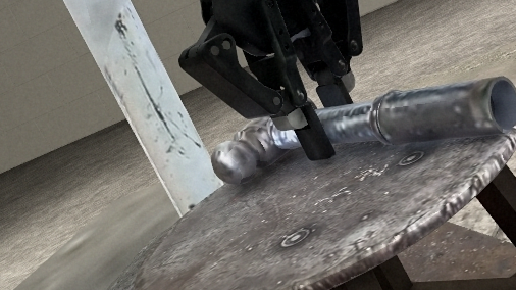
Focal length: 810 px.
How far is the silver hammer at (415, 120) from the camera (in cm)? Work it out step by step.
Real size ~ 2.9 cm
Opposite edges: (412, 89), (418, 141)
Size in pixels = sqrt((418 - 412)**2 + (141 - 89)**2) = 52 px
Depth = focal length * real size / size in pixels = 810 * 2.9 / 52 = 45.2 cm
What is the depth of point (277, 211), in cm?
45.5
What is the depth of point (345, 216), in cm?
40.3
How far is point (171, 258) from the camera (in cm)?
46.0
